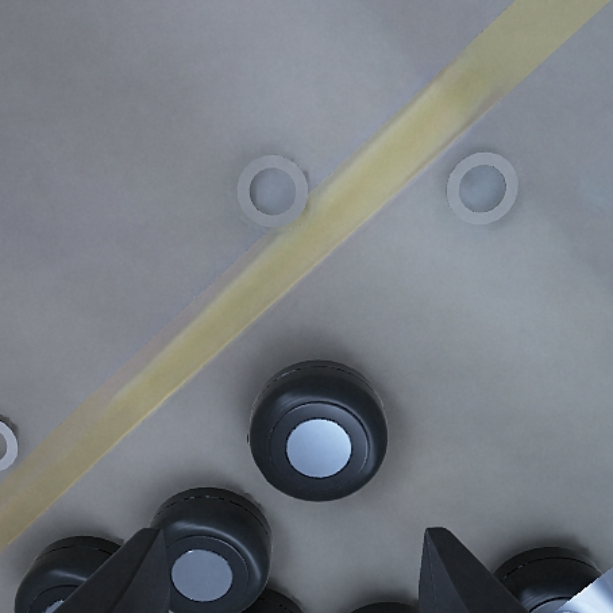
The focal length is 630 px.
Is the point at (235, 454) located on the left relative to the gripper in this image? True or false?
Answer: true
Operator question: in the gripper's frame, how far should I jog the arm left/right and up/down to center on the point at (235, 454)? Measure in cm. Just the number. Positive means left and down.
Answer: (+1.4, +1.8)
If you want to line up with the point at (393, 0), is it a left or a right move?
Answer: right
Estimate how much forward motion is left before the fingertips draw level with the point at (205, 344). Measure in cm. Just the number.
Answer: 5.2
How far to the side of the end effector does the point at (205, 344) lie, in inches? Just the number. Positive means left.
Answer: +0.8
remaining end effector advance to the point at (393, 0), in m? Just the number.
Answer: 0.062
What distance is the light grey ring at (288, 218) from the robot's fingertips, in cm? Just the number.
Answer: 6.5
